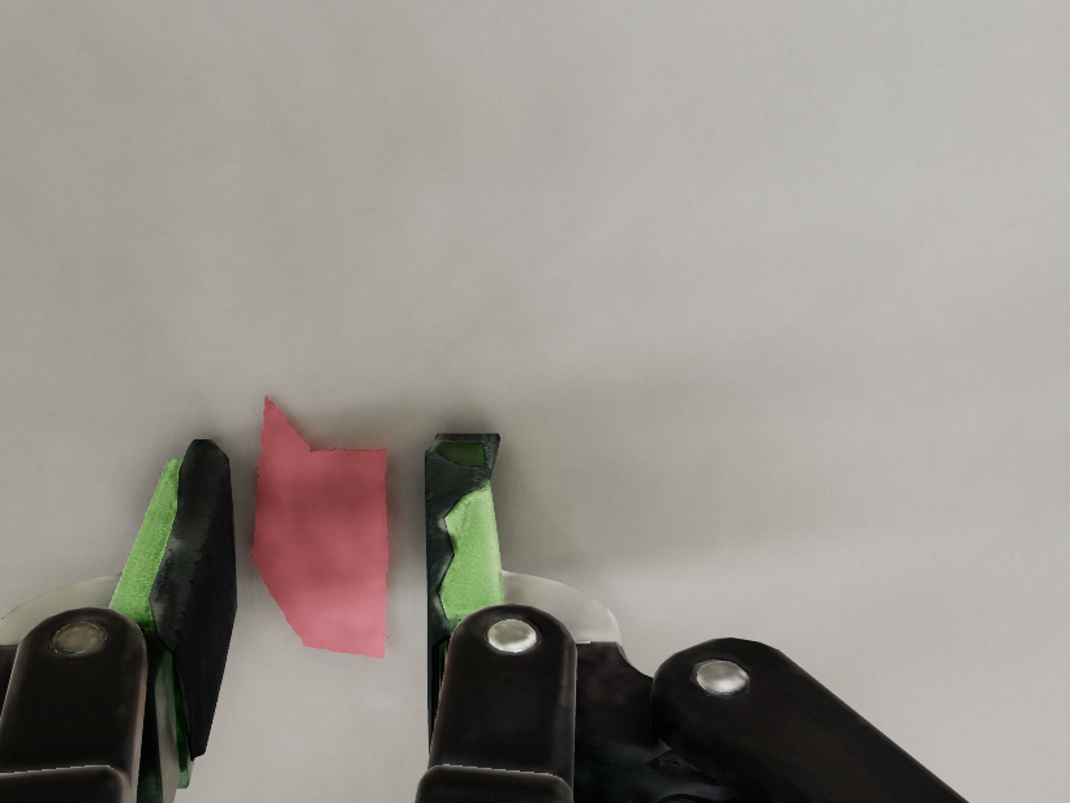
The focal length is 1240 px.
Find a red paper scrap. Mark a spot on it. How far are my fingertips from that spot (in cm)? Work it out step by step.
Where the fingertips would meet: at (329, 522), depth: about 16.2 cm
Red paper scrap: at (306, 520), depth: about 16.1 cm
Ahead = object depth - fingertip depth = 16.1 - 16.2 = -0.1 cm
Right of the fingertips: about -0.3 cm
Down from the fingertips: about 0.0 cm
Total distance = sqrt(ahead^2 + right^2 + down^2) = sqrt((-0.1)^2 + (-0.3)^2 + 0.0^2) = 0.3 cm
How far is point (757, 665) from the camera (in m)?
0.111
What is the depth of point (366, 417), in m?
0.157
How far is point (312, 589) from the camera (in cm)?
16.6
